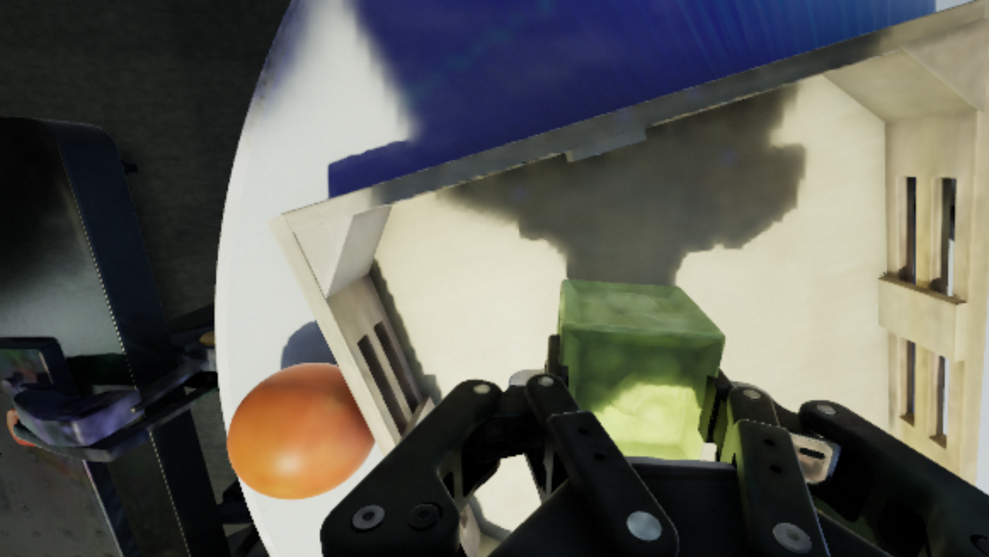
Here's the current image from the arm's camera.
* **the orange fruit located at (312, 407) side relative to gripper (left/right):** Left.
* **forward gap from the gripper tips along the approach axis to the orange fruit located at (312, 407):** 0.6 in.
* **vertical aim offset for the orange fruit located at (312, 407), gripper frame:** 1.5 in down.
